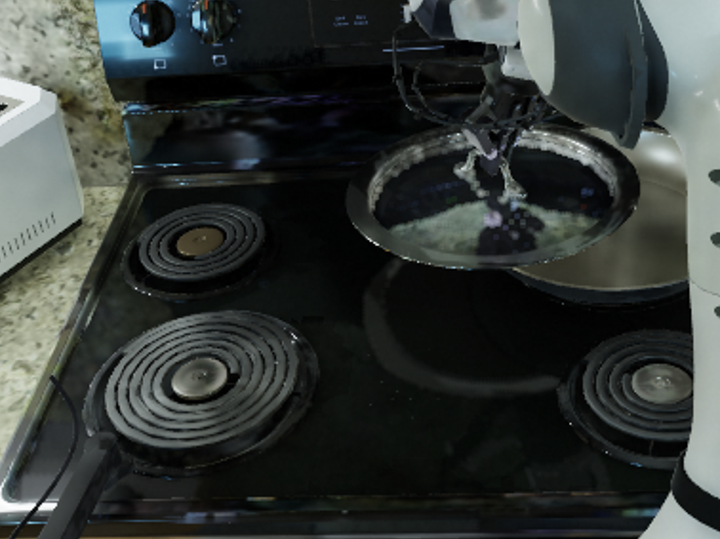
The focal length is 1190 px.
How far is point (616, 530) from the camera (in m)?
0.99
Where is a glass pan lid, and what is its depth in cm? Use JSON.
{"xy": [522, 219], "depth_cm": 121.6}
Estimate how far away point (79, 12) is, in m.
1.50
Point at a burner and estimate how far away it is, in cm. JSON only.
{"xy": [145, 353], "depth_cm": 120.4}
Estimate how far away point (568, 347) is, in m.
1.17
